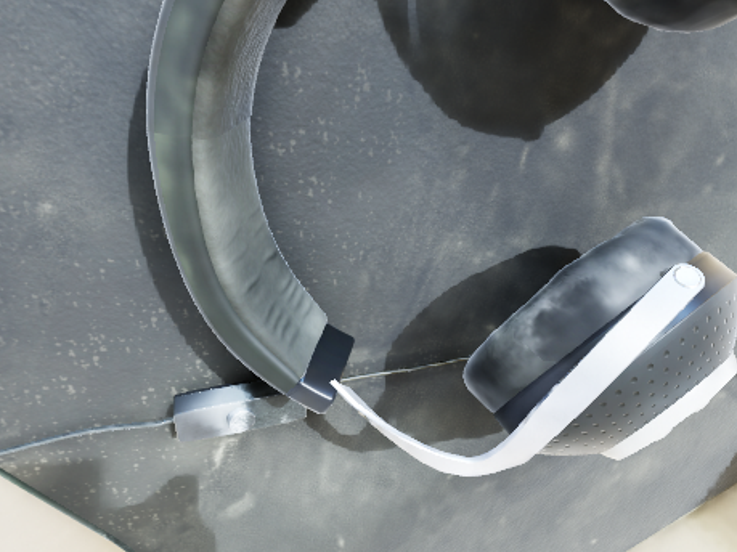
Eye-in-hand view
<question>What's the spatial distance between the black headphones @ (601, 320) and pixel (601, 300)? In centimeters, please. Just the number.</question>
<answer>0.6</answer>
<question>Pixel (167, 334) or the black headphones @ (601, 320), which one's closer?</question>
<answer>black headphones @ (601, 320)</answer>
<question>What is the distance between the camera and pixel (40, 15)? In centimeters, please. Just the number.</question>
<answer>13.6</answer>
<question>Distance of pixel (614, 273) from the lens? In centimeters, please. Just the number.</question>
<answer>16.9</answer>
